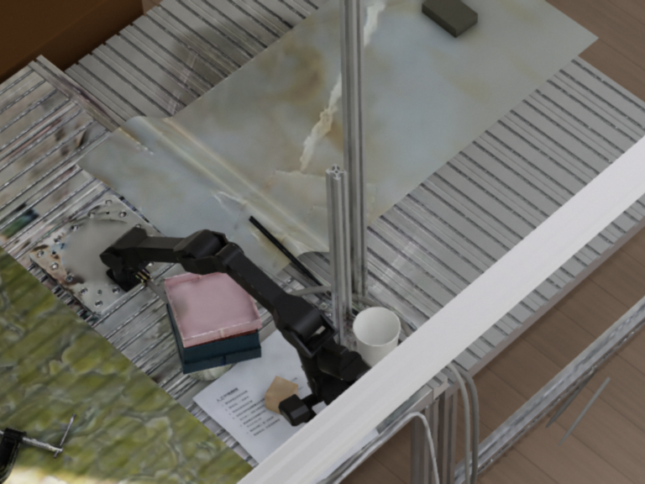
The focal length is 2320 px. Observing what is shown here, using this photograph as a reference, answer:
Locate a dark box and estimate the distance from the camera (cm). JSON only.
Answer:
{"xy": [438, 11], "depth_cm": 517.2}

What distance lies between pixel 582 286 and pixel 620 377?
0.274 meters

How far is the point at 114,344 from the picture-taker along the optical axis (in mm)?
4584

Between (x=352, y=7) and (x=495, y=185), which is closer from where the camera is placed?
(x=352, y=7)

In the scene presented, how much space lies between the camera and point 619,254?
561.8 cm

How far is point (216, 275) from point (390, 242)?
18.64 inches

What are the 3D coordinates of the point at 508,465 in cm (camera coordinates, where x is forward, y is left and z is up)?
(526.7, -42.2, -50.6)

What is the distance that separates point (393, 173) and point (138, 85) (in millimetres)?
613

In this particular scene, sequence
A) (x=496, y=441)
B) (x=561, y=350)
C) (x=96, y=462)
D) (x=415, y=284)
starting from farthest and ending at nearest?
(x=561, y=350)
(x=496, y=441)
(x=415, y=284)
(x=96, y=462)

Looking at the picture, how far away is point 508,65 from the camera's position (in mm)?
5109

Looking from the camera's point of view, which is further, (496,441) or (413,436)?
(496,441)

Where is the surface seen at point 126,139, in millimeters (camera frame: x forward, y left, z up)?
(4895, 412, 216)

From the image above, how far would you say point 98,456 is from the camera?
4.428 meters

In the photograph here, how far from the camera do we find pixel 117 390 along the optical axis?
4.518 meters

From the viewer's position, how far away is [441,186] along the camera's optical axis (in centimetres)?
491.2

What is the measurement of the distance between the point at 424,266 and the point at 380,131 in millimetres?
373

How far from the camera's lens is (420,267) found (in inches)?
188.83

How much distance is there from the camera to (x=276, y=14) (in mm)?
5220
